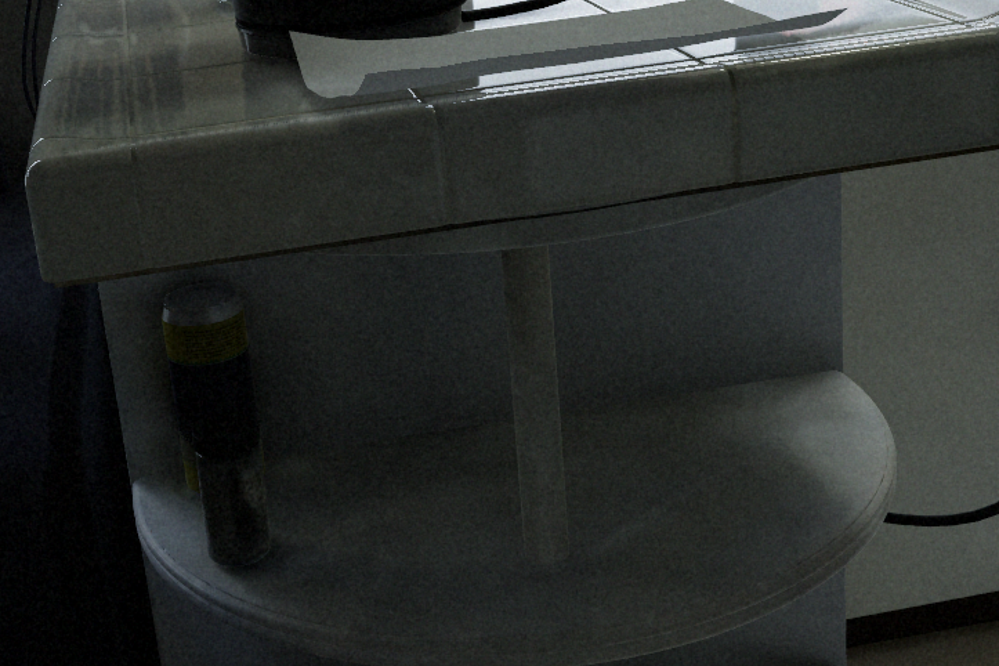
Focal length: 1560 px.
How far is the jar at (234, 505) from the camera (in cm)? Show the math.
True size: about 4.2 cm
Edges: (201, 510), (266, 502)
Size in pixels = sqrt((266 - 201)^2 + (510 - 502)^2) = 65 px
Distance from the camera = focal length * true size / size in pixels = 1560 * 4.2 / 65 = 100.8 cm
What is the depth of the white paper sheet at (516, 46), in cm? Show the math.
True size: about 29.7 cm
Edges: (299, 65), (834, 19)
Size in pixels = sqrt((834 - 299)^2 + (65 - 19)^2) = 537 px
Distance from the camera = focal length * true size / size in pixels = 1560 * 29.7 / 537 = 86.3 cm
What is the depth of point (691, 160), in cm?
81.4
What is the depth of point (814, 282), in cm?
117.8
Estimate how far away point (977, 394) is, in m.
1.788
